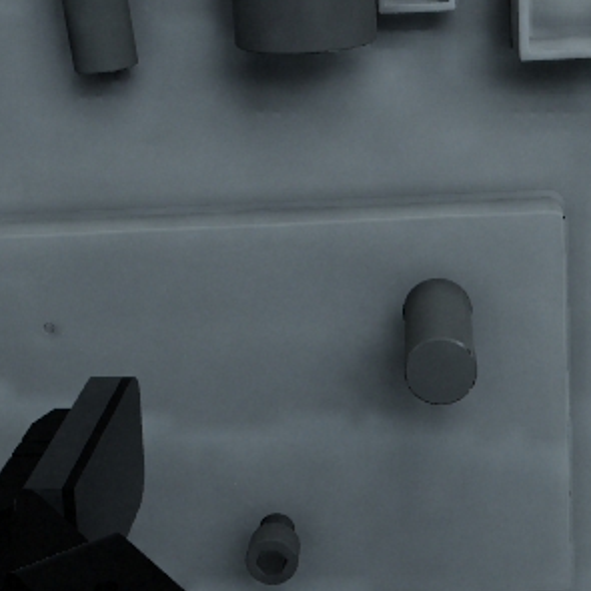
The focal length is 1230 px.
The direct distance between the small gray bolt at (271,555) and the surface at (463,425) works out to 58 mm.
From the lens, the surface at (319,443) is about 318 mm away.
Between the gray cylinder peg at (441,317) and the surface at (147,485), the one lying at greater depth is the surface at (147,485).
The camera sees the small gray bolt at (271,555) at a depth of 319 mm.
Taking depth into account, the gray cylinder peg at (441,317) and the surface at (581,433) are 72 mm apart.
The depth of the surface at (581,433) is 326 mm.
